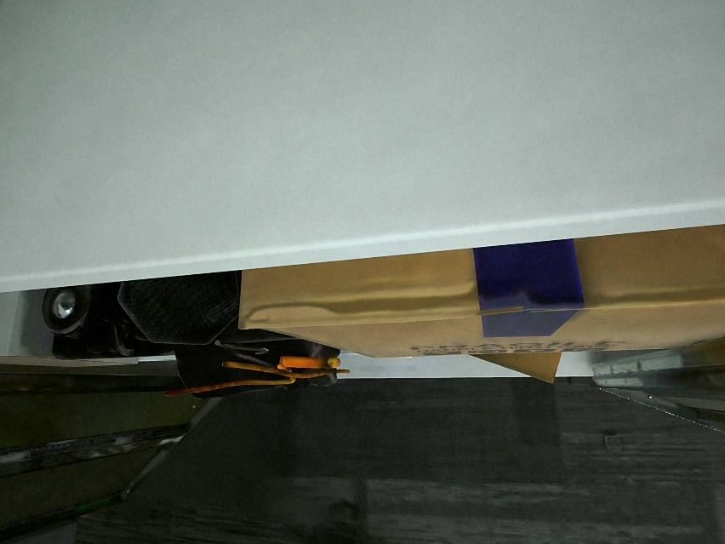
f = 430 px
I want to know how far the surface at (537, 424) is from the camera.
Around 102.9 cm.
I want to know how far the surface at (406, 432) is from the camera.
Around 111.6 cm.
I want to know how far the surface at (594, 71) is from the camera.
Around 11.5 cm.
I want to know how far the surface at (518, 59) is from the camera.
Around 12.2 cm.
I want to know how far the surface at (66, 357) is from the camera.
Around 51.8 cm.
